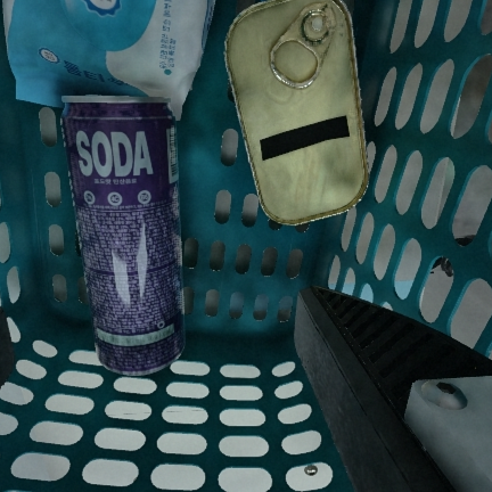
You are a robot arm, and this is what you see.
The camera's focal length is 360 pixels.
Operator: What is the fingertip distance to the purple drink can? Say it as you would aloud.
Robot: sixty-nine millimetres
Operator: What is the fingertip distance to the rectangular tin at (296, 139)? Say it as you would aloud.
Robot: one hundred nine millimetres
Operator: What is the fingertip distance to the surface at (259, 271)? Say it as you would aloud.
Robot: one hundred thirty-five millimetres
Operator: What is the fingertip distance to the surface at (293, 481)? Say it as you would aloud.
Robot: three hundred nine millimetres
